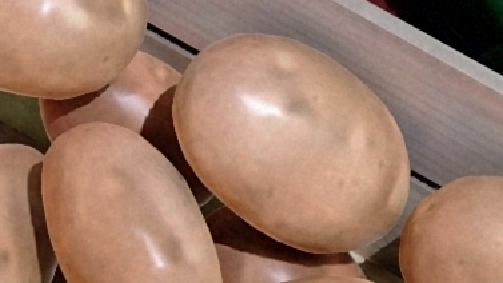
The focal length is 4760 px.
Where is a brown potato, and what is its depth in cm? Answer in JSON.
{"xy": [252, 112], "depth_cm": 150.4}
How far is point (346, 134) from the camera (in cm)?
151.4
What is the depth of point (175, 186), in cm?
152.2
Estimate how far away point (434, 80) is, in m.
1.54
